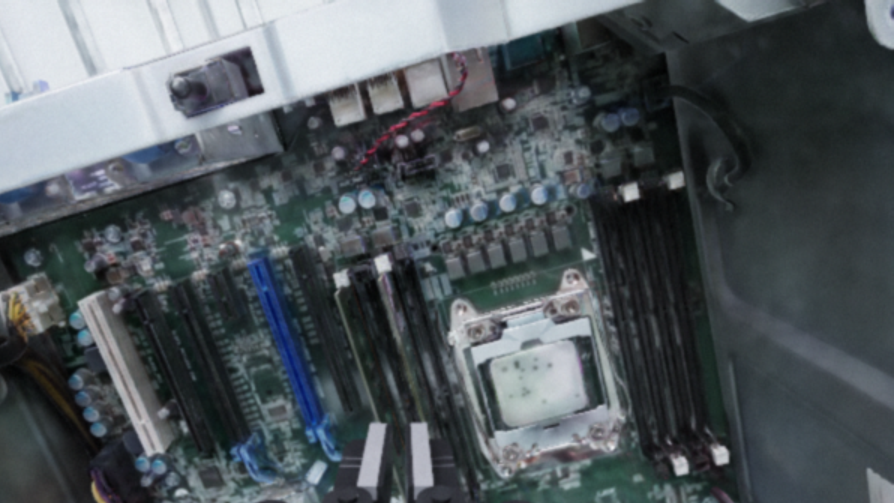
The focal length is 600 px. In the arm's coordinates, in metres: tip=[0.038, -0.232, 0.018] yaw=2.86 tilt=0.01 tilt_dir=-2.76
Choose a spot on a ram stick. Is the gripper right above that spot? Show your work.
Ram stick: at (414, 376)
Where the gripper would land: (402, 356)
Offset right in the picture ≈ 0.006 m
Offset up in the picture ≈ -0.014 m
Picture right, in the arm's axes = (cos(yaw), sin(yaw)) = (cos(2.86), sin(2.86)) = (-0.961, 0.278)
Picture up, in the arm's axes = (-sin(yaw), cos(yaw)) = (-0.278, -0.961)
Move = offset right × picture right + offset up × picture up = 0.006 × (-0.961, 0.278) + (-0.014) × (-0.278, -0.961) = (-0.002, 0.015) m
Target = tip + move = (0.038, -0.232) + (-0.002, 0.015) = (0.036, -0.217) m
Length of the move = √((-0.002)² + 0.015²) = 0.015 m
Lined up (within 0.02 m)? 0.015 < 0.02, so yes
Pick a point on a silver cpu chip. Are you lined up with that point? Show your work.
Silver cpu chip: at (561, 389)
Where the gripper would land: (402, 356)
Offset right in the picture ≈ 0.080 m
Offset up in the picture ≈ -0.028 m
Picture right, in the arm's axes = (cos(yaw), sin(yaw)) = (cos(2.86), sin(2.86)) = (-0.961, 0.278)
Picture up, in the arm's axes = (-sin(yaw), cos(yaw)) = (-0.278, -0.961)
Move = offset right × picture right + offset up × picture up = 0.080 × (-0.961, 0.278) + (-0.028) × (-0.278, -0.961) = (-0.069, 0.049) m
Target = tip + move = (0.038, -0.232) + (-0.069, 0.049) = (-0.031, -0.183) m
Length of the move = √((-0.069)² + 0.049²) = 0.085 m
Lined up (within 0.02 m)? 0.085 ≥ 0.02, so no
